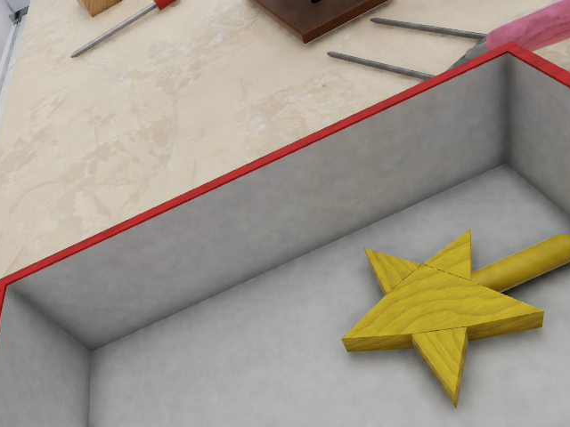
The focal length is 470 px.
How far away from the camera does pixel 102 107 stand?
0.420m

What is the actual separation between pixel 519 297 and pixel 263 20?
0.354 m

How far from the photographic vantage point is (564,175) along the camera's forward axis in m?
0.181

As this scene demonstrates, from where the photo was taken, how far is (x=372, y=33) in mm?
354

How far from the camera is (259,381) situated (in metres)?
0.183

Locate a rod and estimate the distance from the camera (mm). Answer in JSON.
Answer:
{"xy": [98, 40], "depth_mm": 537}

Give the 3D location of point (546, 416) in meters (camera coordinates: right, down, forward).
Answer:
(0.080, 0.062, 0.146)

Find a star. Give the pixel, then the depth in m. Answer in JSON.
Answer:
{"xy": [430, 293], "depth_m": 0.174}

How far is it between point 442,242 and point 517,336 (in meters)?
0.049

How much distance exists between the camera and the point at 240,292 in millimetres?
216

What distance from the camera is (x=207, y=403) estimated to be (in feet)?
0.600

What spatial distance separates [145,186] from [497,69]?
22.1 cm

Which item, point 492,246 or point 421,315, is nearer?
point 421,315

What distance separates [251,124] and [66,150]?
17.3 cm

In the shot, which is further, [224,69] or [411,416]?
[224,69]

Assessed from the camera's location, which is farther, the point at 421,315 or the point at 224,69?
the point at 224,69

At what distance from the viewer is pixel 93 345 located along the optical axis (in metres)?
0.217

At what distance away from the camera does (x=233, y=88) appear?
36.5 cm

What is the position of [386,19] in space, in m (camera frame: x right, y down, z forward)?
(0.077, -0.150, 0.362)
